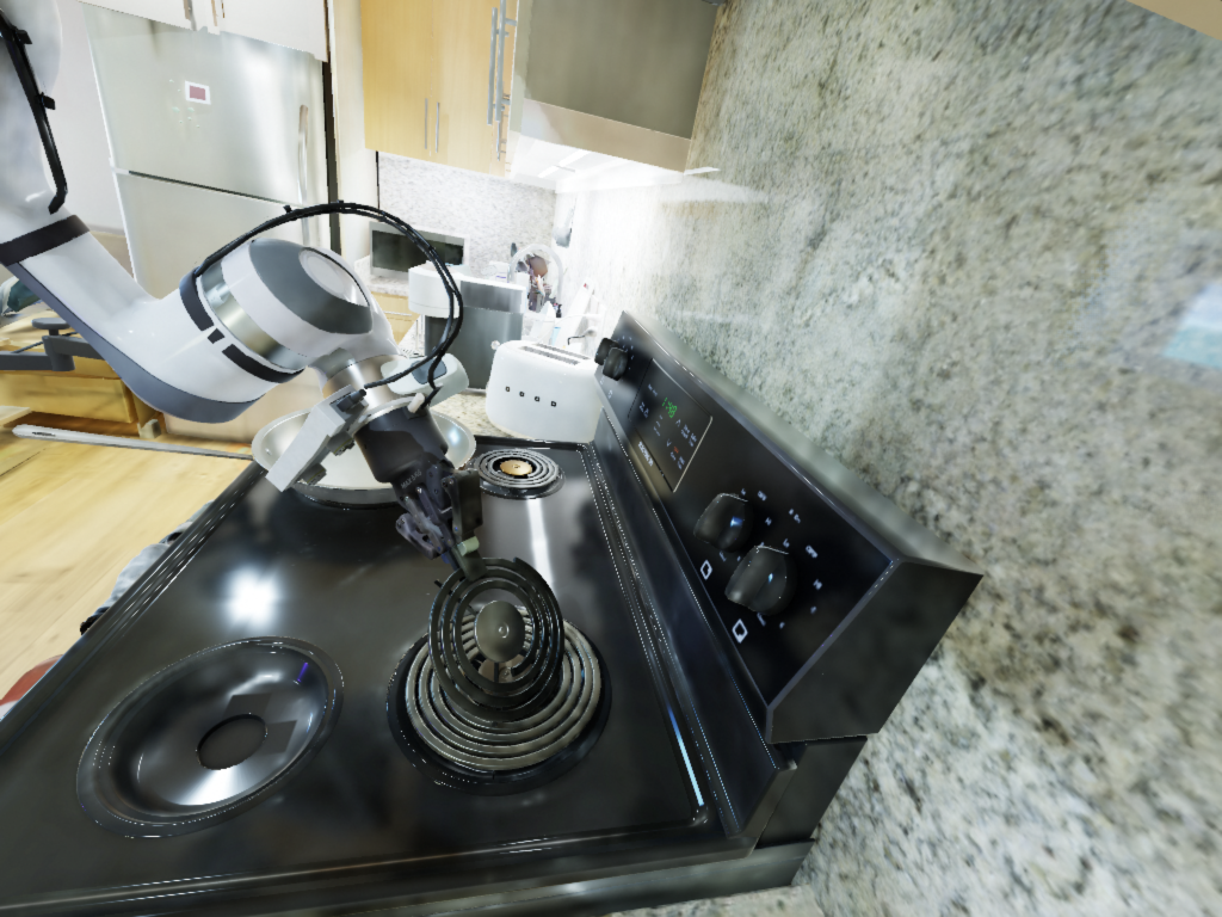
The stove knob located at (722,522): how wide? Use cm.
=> 4.1 cm.
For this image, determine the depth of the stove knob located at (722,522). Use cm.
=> 42.2 cm.
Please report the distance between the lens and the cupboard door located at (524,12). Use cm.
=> 72.4 cm.
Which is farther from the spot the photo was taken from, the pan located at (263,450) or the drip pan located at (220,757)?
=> The pan.
